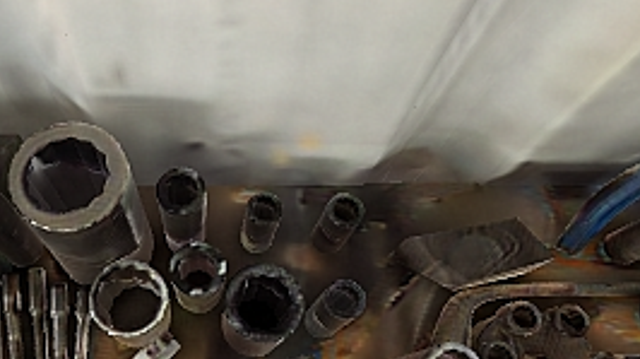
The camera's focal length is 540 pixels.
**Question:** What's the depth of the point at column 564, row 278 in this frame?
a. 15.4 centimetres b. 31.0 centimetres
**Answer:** b. 31.0 centimetres

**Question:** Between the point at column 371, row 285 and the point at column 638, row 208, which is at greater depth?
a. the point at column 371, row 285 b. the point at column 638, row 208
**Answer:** b. the point at column 638, row 208

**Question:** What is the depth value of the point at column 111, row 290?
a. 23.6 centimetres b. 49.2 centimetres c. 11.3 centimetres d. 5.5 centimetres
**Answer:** a. 23.6 centimetres

